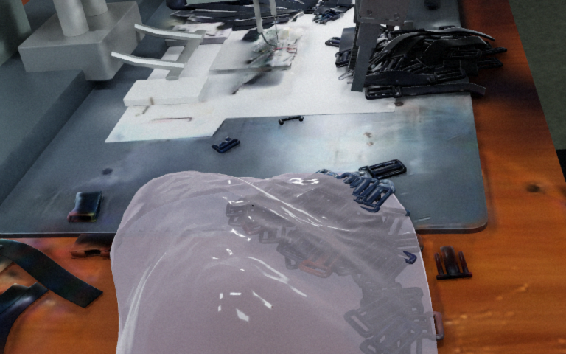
- further back: the dark plastic buckle seen at x=396, y=163 or the sewing machine seen at x=53, y=34: The sewing machine
- further back: the pronged buckle seen at x=455, y=271 or the black strap seen at x=33, y=256: The black strap
- further back: the surface at x=60, y=17 or the surface at x=441, y=144: The surface at x=60, y=17
- further back: the surface at x=186, y=156 or the surface at x=512, y=306: The surface at x=186, y=156
- further back: the surface at x=306, y=13 or the surface at x=77, y=96: The surface at x=306, y=13
- the surface at x=91, y=353 distance from viewpoint: 561 millimetres
